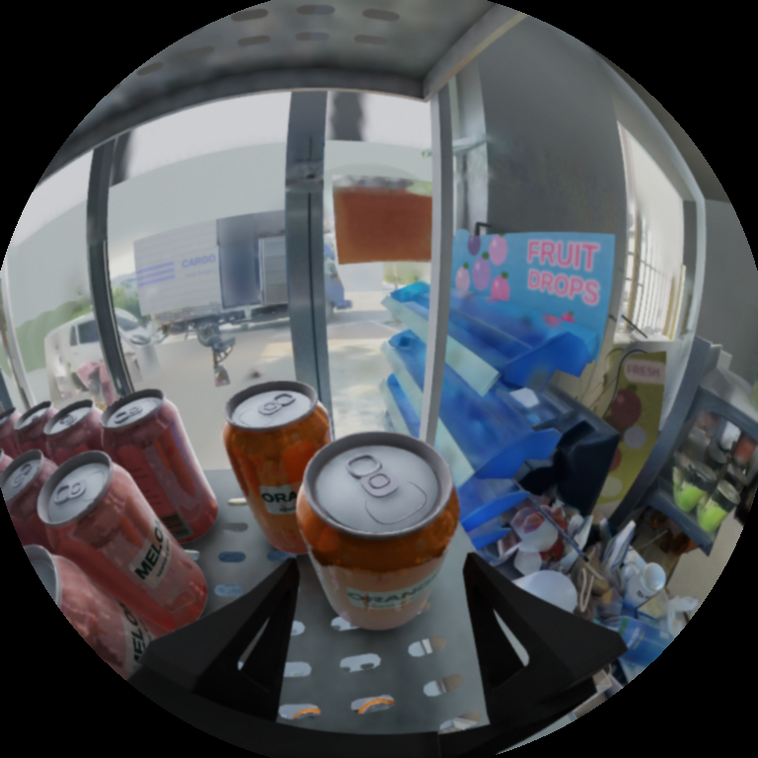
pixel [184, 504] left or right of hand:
Left.
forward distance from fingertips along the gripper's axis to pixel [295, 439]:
4 centimeters.
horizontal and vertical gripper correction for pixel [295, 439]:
Left: 4 centimeters, up: 5 centimeters.
